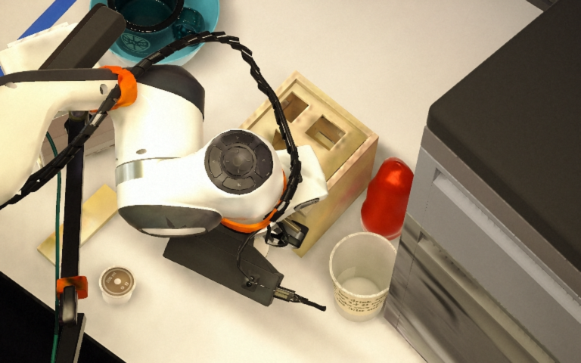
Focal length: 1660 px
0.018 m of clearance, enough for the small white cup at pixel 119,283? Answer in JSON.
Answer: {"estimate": false}
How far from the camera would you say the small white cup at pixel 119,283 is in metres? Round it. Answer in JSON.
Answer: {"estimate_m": 2.1}
